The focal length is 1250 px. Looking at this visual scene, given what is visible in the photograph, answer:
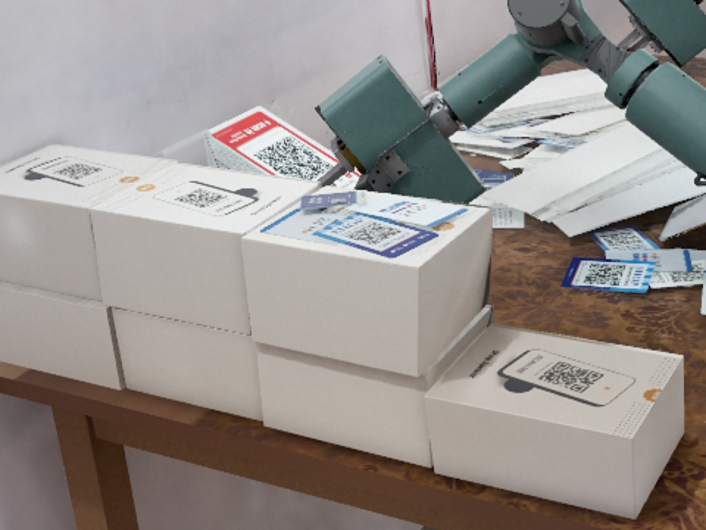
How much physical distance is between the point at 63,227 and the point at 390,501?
1.218 ft

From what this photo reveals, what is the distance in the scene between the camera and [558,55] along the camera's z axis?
42.21 inches

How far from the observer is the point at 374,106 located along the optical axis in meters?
1.098

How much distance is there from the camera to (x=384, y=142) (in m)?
1.112

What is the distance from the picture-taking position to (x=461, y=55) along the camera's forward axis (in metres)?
2.029

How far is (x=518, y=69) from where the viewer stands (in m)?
1.093

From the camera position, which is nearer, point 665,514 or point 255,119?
point 665,514

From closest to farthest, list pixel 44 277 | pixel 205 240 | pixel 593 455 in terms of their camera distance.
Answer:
1. pixel 593 455
2. pixel 205 240
3. pixel 44 277

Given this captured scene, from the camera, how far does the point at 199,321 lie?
105.6cm

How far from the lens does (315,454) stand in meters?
1.019

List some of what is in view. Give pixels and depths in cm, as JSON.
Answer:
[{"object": "carton", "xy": [608, 407], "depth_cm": 89.9}, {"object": "white box", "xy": [294, 290], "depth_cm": 97.6}]

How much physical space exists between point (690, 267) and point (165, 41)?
61.6cm

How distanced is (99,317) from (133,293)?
0.051 m

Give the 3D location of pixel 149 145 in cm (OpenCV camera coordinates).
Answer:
(-22.5, -13.2, 138.3)

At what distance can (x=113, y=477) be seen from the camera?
127.8cm

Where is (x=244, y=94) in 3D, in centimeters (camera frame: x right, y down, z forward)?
(-13.2, -20.7, 152.6)

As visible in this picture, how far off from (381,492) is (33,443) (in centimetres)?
46.2

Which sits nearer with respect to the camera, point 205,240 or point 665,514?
point 665,514
